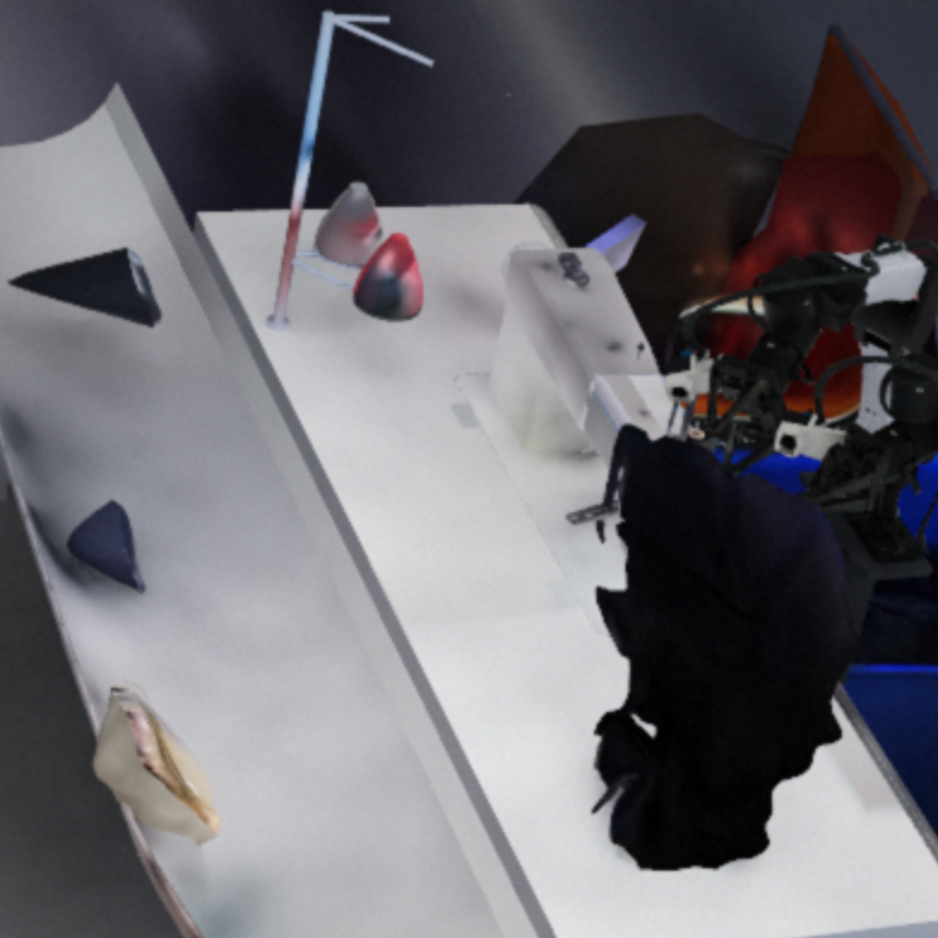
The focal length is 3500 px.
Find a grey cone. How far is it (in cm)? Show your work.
Position in the image: (342, 236)
Edge pixels: (330, 259), (373, 202)
Size in the image = sqrt((373 - 330)^2 + (259 - 202)^2) = 71 px
True size ≈ 9.4 cm
Distance = focal length * true size / size in the image = 3500 * 9.4 / 71 = 463.4 cm
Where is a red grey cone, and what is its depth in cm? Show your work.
Position in the image: (388, 297)
Edge pixels: (388, 238), (388, 316)
Size in the image = 316 - 238 = 78 px
True size ≈ 10.1 cm
Distance = focal length * true size / size in the image = 3500 * 10.1 / 78 = 453.2 cm
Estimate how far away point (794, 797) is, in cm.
410.9
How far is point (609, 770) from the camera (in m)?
3.98
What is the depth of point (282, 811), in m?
4.13
